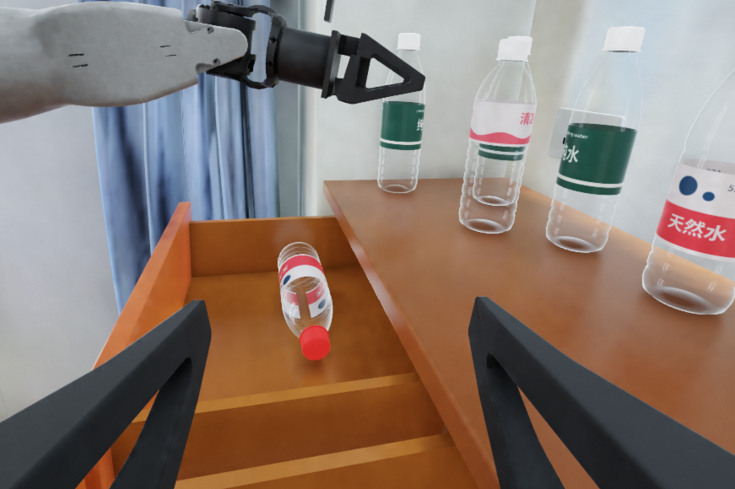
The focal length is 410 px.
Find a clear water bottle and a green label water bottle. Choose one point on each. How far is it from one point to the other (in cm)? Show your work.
Clear water bottle: pixel (504, 136), depth ≈ 43.8 cm
Green label water bottle: pixel (605, 169), depth ≈ 40.5 cm
Difference in the image plane ≈ 9.7 cm
Depth difference = 43.8 - 40.5 = 3.3 cm
Distance = sqrt(difference in the image plane^2 + depth difference^2) = sqrt(9.7^2 + 3.3^2) = 10.2 cm
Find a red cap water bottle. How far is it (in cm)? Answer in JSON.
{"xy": [689, 268], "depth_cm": 32.3}
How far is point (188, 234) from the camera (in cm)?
59.8
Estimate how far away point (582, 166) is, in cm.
41.3
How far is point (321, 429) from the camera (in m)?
0.31
